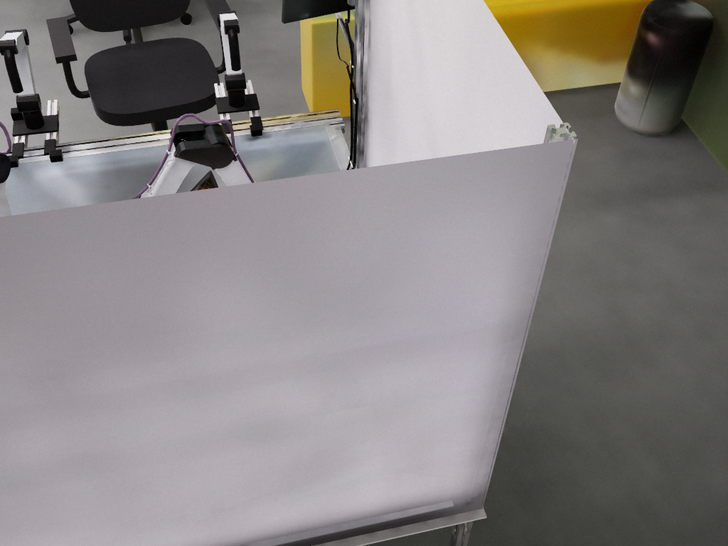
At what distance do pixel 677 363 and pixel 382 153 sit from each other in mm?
1455

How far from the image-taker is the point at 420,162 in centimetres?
108.7

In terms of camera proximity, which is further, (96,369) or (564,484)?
(564,484)

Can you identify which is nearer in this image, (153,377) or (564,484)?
(153,377)

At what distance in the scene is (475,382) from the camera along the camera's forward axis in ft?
4.87

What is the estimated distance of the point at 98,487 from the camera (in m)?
1.44

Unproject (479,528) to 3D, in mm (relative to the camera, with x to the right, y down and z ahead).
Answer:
(343, 760, 2561)

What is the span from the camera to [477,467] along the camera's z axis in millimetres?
1708

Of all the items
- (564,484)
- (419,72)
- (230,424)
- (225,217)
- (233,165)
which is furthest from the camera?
(564,484)

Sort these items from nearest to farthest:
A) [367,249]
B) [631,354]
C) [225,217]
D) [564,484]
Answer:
[225,217], [367,249], [564,484], [631,354]

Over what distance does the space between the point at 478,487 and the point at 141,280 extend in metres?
0.94

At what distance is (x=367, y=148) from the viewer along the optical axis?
2.39m

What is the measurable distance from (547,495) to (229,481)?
1412 millimetres

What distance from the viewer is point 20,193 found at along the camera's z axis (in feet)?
7.80

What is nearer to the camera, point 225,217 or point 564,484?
point 225,217

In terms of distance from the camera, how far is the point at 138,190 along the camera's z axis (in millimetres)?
2399

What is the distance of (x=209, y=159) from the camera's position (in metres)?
1.93

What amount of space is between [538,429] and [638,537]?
44.5cm

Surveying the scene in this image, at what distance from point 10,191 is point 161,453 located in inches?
50.28

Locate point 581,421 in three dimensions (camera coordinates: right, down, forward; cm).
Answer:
(71.6, 48.7, 283.3)

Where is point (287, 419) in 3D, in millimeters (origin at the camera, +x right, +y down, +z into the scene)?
(-126, 242, 1426)

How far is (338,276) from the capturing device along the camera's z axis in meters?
1.20

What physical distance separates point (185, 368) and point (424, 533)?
4.888 ft
